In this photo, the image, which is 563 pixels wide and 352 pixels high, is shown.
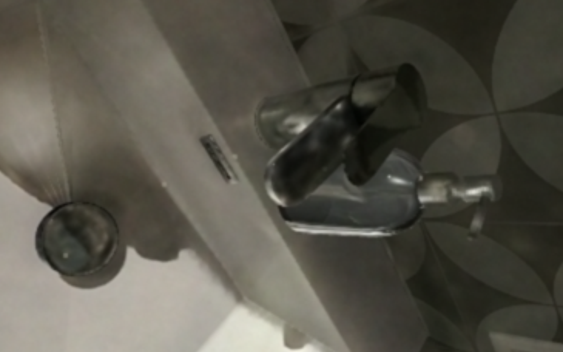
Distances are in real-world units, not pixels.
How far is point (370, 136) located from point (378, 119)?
16mm

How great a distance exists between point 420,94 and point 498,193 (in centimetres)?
9.1

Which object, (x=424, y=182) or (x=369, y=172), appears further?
(x=424, y=182)

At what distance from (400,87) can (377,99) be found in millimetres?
18

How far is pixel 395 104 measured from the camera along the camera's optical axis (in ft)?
1.020

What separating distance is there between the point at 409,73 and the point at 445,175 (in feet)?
0.259

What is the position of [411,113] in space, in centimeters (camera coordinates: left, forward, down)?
(-9.3, 32.6, -4.5)

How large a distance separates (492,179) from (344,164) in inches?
4.63

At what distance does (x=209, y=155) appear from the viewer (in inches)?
16.47

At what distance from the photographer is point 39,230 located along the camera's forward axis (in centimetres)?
41.8

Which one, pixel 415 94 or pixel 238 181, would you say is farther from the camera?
pixel 238 181

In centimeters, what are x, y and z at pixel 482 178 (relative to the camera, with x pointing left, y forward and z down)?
(-14.1, 31.6, 0.2)

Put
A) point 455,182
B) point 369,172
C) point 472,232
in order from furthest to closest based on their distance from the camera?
point 455,182
point 472,232
point 369,172

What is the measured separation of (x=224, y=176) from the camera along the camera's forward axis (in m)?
0.425

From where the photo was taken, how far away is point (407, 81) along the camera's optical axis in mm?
327

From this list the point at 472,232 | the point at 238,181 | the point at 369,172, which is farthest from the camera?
the point at 238,181

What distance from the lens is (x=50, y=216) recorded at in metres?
0.424

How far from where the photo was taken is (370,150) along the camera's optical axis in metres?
0.284

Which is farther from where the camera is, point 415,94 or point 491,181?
point 415,94

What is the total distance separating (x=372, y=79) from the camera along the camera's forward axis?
0.331m

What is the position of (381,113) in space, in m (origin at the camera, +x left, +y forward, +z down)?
(-0.065, 0.297, -0.040)

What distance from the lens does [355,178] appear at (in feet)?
0.894
